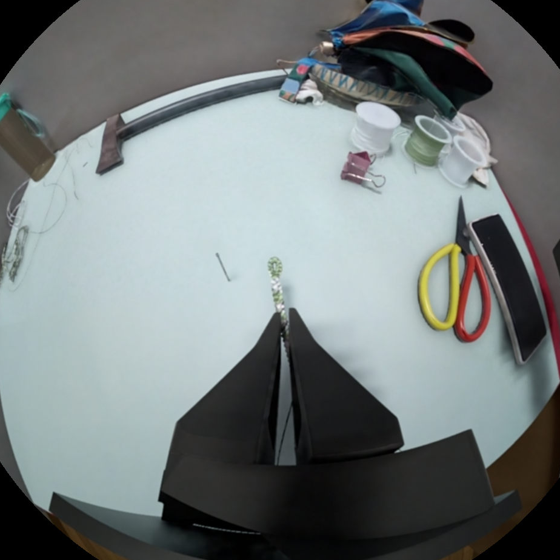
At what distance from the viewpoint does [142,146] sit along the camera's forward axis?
234 millimetres

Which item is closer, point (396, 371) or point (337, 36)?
point (396, 371)

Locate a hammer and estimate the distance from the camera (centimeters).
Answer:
(116, 134), 22.3 centimeters

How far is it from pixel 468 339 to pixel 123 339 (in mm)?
293

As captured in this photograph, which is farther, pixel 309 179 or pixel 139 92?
pixel 139 92

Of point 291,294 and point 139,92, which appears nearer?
point 291,294

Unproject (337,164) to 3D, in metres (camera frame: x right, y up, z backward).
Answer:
(0.059, 0.118, -0.216)

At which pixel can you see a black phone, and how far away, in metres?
[502, 245], 0.177 metres

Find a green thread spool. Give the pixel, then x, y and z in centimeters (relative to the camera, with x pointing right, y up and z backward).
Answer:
(418,148), at (15.5, 14.7, -20.3)

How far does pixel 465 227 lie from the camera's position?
187 mm

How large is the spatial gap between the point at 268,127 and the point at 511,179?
1.141 ft

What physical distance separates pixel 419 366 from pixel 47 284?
0.388 meters

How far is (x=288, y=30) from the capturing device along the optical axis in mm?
219

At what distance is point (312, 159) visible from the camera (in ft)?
0.714

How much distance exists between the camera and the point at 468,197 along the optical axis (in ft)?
0.682

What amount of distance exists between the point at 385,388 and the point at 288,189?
0.188 metres

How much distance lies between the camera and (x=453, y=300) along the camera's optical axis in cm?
16.5

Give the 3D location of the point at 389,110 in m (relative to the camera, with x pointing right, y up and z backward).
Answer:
(0.117, 0.182, -0.187)

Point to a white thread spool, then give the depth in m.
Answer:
[376, 120], 0.179 m

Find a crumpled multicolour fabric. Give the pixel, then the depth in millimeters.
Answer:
(439,66), 149 millimeters

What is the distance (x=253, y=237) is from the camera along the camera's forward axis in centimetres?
19.1

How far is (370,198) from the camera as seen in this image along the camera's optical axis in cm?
20.3
